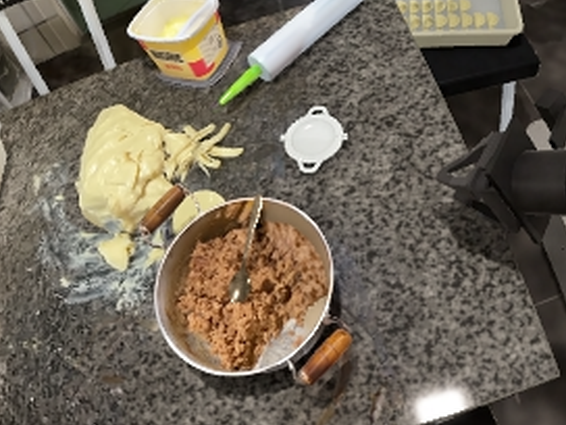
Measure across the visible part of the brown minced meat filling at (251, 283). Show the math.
Real size ≈ 16.9 cm
Edges: (187, 345), (303, 235)
Size in pixels = √((303 − 187)² + (345 − 235)²) = 160 px
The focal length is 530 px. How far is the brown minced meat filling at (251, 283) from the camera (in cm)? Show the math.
Distance = focal length × real size / size in pixels = 530 × 16.9 / 160 = 56.0 cm
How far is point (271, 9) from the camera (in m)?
1.942
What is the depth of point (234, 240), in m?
0.565
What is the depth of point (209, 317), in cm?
51.3
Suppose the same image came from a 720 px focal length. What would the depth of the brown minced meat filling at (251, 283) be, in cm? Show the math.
Distance = focal length × real size / size in pixels = 720 × 16.9 / 160 = 76.0 cm
